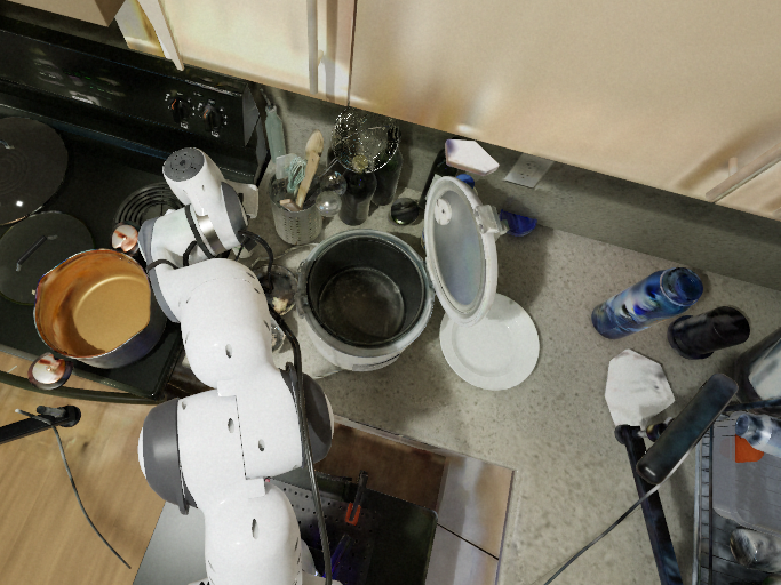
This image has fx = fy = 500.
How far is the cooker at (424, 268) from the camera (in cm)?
92.3
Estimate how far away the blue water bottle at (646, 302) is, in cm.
100.0
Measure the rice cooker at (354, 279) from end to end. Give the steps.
Actual size ≈ 23.8 cm
Endpoints: (324, 250), (408, 333)
Apparent size = sqrt((408 - 324)^2 + (333 - 250)^2) = 118 px
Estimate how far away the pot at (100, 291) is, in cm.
103.8
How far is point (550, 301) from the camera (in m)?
1.221
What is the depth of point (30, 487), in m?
1.835
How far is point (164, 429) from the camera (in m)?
0.522
